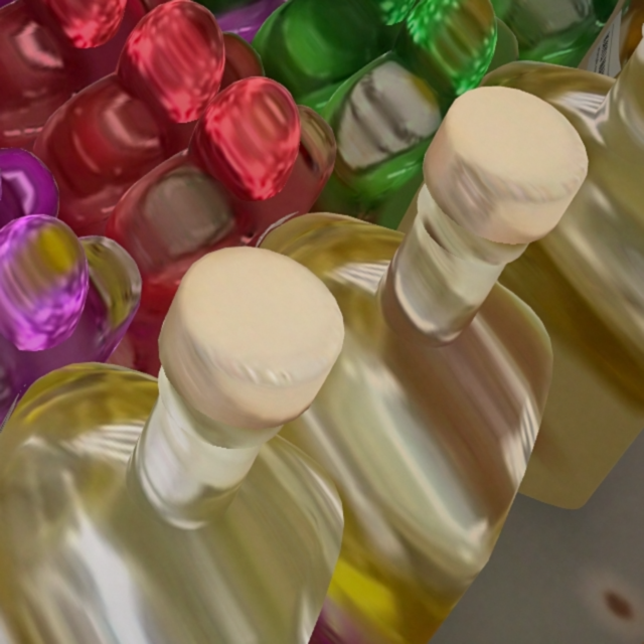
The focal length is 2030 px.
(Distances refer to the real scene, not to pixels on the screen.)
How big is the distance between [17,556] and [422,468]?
99mm

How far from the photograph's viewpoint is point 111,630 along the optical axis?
406 millimetres

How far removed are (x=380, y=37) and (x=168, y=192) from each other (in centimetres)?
10.5

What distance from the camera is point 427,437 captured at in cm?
46.1

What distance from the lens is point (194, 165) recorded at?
1.675ft

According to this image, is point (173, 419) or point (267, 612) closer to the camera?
point (173, 419)

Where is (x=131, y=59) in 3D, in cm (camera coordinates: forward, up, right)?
(51.6, 6.7, -4.9)

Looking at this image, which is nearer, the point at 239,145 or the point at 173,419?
the point at 173,419

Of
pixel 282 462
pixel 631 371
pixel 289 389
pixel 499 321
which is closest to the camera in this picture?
pixel 289 389

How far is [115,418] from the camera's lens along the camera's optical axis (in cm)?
43.1

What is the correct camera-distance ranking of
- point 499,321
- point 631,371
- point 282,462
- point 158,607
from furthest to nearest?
point 631,371 → point 499,321 → point 282,462 → point 158,607

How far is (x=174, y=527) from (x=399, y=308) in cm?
8.1

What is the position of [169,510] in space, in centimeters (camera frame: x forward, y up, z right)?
(40.8, -3.8, -3.1)

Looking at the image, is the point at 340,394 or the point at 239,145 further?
the point at 239,145

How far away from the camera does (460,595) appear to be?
483 mm

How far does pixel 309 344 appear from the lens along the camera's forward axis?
37.5 centimetres

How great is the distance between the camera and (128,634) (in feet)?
1.335

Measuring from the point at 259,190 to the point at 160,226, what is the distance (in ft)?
0.092

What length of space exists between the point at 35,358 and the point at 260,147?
8.0cm

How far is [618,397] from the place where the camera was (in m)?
0.552

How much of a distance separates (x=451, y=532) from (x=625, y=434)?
0.370 feet

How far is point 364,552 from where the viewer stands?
47.7cm

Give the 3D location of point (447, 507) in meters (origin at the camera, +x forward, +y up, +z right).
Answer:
(0.463, -0.042, 0.029)
